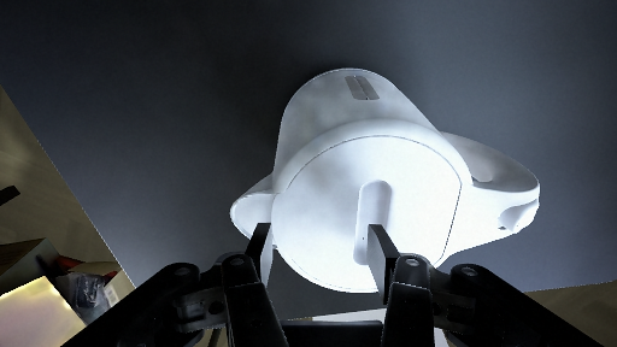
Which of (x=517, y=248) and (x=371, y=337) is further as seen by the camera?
(x=517, y=248)

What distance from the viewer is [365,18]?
26.8cm

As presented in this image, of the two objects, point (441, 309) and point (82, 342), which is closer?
point (82, 342)

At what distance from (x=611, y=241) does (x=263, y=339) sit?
1.625 feet

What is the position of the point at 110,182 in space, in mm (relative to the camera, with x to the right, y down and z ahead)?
(-234, 11, 354)

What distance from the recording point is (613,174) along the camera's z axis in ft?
1.087

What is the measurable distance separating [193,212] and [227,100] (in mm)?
151

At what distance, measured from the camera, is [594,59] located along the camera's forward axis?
0.278 metres

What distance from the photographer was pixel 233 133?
12.65 inches

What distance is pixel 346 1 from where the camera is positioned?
26.2 cm

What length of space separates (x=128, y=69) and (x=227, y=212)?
185mm

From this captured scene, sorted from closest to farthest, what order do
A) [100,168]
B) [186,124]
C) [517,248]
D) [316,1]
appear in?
[316,1], [186,124], [100,168], [517,248]

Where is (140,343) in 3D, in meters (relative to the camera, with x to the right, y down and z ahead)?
(-0.047, 0.047, 0.083)

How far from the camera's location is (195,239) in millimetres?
390

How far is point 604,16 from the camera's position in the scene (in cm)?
26.2

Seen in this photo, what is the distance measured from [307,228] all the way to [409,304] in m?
0.095

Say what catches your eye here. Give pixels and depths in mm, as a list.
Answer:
- white electric kettle [347,123]: 153 mm

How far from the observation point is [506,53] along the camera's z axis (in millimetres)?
278
